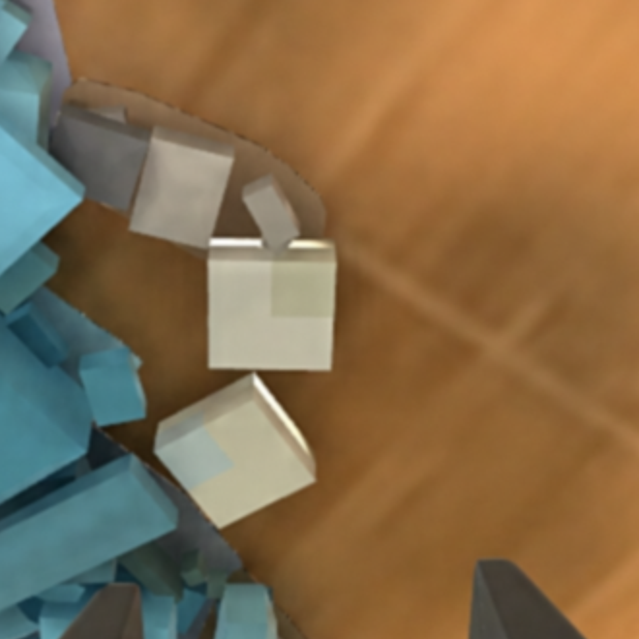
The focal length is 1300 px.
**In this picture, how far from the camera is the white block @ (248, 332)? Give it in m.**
0.157 m.

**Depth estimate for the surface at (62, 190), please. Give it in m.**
0.139 m.

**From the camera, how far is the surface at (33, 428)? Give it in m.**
0.157 m.

